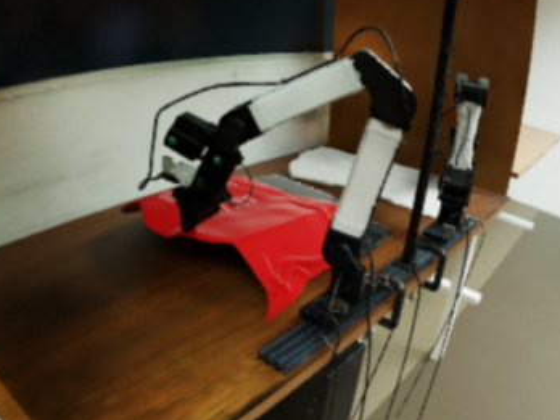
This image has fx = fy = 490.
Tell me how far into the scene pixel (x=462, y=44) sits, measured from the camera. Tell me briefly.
The distance between the lens and pixel (x=462, y=44) is 5 feet.
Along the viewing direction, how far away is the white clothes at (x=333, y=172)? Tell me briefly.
From the viewpoint of this photo, the white clothes at (x=333, y=172) is 5 feet away.
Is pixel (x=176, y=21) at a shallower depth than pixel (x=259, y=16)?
Yes
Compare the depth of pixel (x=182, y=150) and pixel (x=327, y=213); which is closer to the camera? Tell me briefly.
Of pixel (x=182, y=150) and pixel (x=327, y=213), the lower depth value goes to pixel (x=182, y=150).
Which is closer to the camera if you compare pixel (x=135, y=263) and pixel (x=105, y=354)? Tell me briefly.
From the camera's viewpoint, the closer of pixel (x=135, y=263) and pixel (x=105, y=354) is pixel (x=105, y=354).
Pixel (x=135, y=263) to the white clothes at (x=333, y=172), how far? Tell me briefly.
The distance from pixel (x=135, y=263) to the white clothes at (x=333, y=172) is 3 feet.
